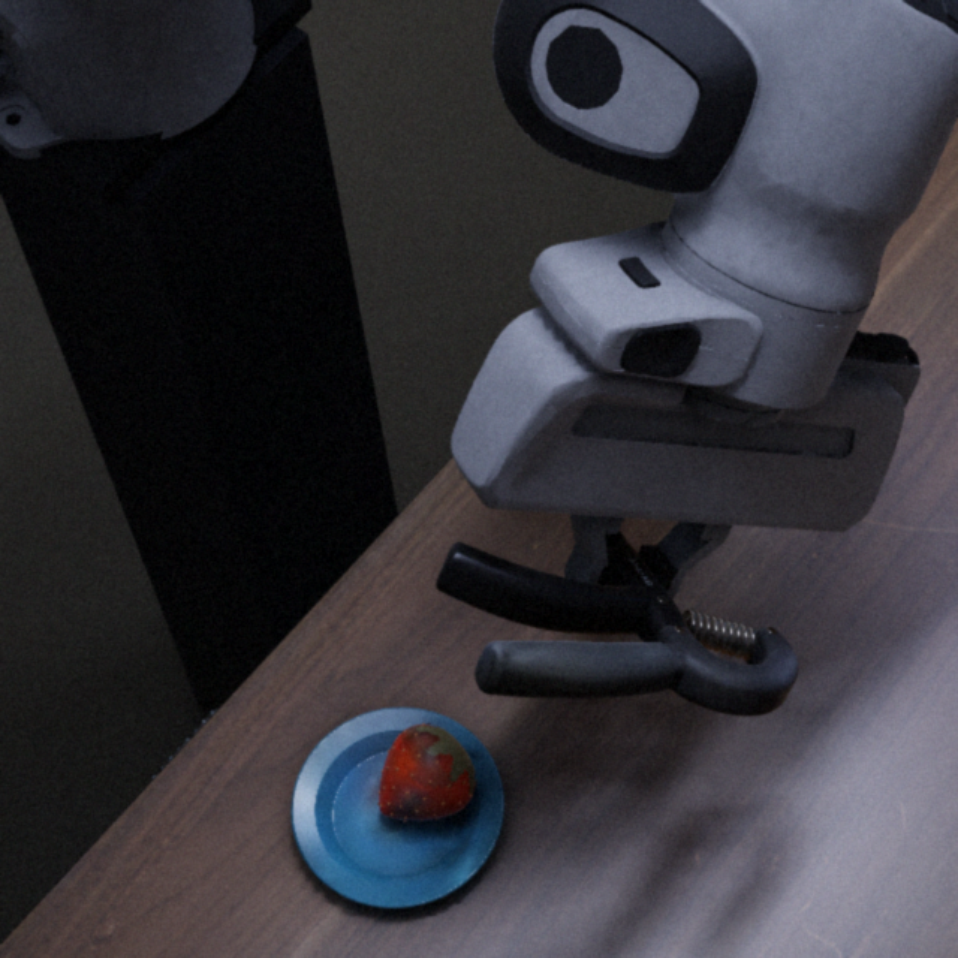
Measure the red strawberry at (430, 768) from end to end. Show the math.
True span ≈ 4.3 cm
Endpoints: (424, 820), (435, 727)
Span in the image = √((435 − 424)² + (820 − 727)²) = 94 px
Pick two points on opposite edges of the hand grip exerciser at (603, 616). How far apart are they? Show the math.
True span ≈ 13.7 cm
Endpoints: (470, 605), (779, 631)
Span in the image = √((779 − 470)² + (631 − 605)²) = 310 px
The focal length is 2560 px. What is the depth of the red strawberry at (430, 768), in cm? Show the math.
Depth = focal length × true span ÷ span in the image = 2560 × 4.3 ÷ 94 = 117.1 cm
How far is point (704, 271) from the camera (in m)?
0.996
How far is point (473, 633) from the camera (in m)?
1.240
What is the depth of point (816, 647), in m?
1.225
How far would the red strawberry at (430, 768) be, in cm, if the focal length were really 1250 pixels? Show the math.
Depth = focal length × true span ÷ span in the image = 1250 × 4.3 ÷ 94 = 57.2 cm
